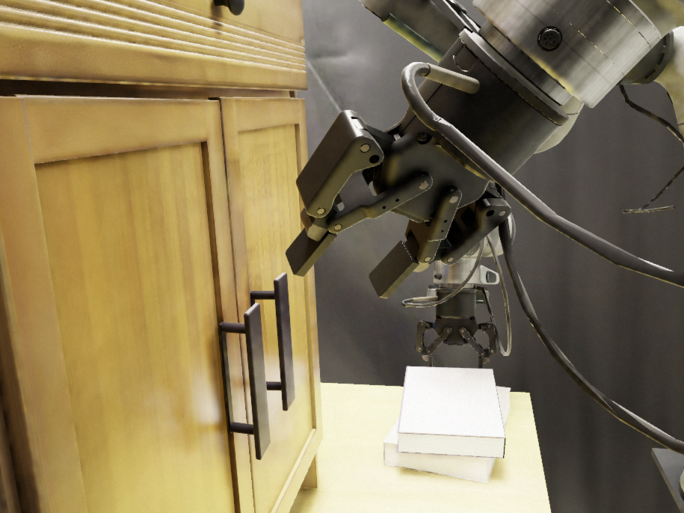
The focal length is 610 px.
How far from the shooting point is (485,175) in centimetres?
33.1

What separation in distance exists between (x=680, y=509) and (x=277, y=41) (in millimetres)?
817

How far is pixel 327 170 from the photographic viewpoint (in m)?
0.330

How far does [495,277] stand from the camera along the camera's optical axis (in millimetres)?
1171

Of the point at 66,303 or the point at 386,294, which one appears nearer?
the point at 66,303

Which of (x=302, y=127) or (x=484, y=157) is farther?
(x=302, y=127)

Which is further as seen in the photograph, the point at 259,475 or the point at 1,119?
the point at 259,475

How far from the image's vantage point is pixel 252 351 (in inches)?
20.35

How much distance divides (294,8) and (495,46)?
47.4 centimetres

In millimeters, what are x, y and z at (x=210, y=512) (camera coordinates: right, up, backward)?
(-113, -219, -528)

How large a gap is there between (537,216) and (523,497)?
0.761 meters

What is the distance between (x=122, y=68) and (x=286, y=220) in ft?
1.248

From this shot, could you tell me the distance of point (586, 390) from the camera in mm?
331

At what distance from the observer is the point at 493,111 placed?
311mm

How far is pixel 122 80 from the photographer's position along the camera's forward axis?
37.0cm

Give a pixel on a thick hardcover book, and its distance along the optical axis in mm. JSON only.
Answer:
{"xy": [428, 407], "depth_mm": 994}

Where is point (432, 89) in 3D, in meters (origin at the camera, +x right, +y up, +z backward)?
(0.049, 0.091, -0.329)

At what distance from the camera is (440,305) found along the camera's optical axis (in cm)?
113.6
